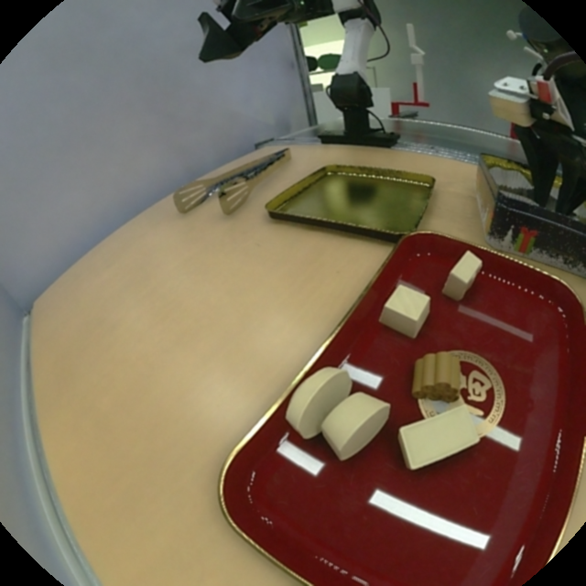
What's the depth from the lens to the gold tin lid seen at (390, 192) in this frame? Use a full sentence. The gold tin lid seen at (390, 192) appears at a camera distance of 29.8 centimeters.
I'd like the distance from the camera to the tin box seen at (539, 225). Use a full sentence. The image puts the tin box seen at (539, 225) at a depth of 14.7 centimeters.
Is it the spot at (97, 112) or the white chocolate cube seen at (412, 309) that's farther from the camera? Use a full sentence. Depth comparison of the spot at (97, 112) and the white chocolate cube seen at (412, 309): the farther is the spot at (97, 112).
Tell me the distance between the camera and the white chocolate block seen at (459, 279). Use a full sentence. The depth of the white chocolate block seen at (459, 279) is 14.5 centimeters.
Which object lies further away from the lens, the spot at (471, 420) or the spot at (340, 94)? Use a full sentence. In this photo, of the spot at (471, 420) and the spot at (340, 94), the more distant one is the spot at (340, 94).
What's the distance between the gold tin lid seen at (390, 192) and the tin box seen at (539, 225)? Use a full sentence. The Euclidean distance from the gold tin lid seen at (390, 192) to the tin box seen at (539, 225) measures 19.1 centimeters.
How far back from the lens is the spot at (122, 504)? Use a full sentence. In this image, the depth of the spot at (122, 504) is roughly 9.2 centimeters.
